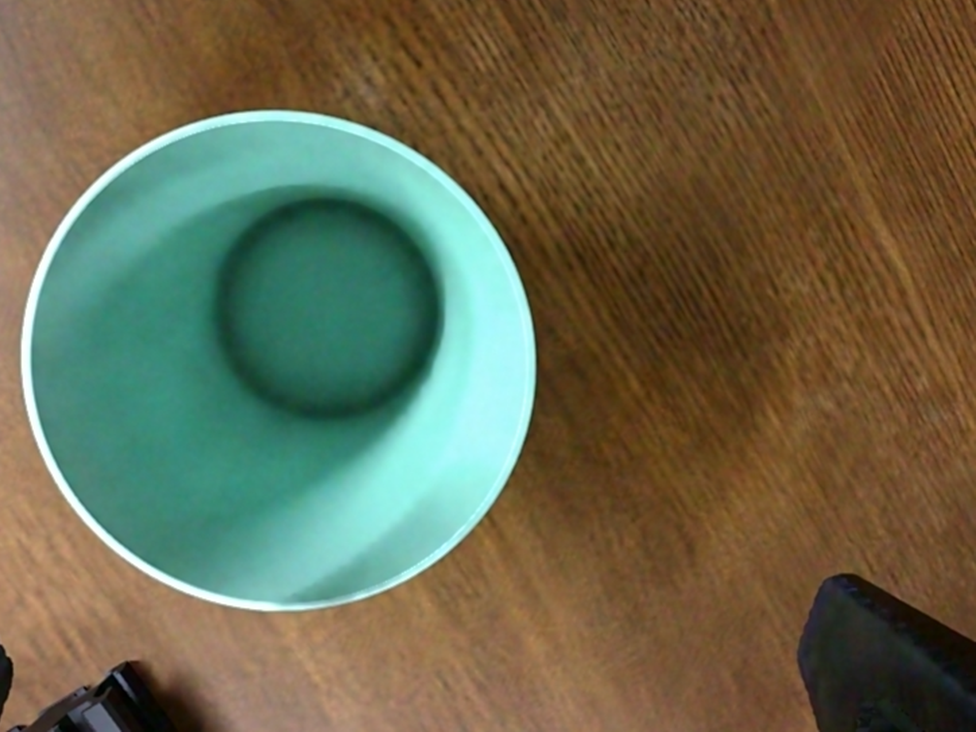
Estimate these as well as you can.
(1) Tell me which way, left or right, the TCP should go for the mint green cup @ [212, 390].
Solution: left
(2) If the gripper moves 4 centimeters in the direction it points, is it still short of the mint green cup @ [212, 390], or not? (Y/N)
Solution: Y
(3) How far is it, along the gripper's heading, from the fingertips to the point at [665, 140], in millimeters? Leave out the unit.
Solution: 136
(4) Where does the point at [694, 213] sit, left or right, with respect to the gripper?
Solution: right
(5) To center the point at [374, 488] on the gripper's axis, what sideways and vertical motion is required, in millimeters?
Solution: 10 to the left and 29 down
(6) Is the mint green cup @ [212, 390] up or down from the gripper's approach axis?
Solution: down
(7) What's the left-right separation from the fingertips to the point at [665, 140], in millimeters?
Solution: 59 to the right
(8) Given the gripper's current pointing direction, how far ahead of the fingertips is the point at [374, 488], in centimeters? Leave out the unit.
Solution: 6.5
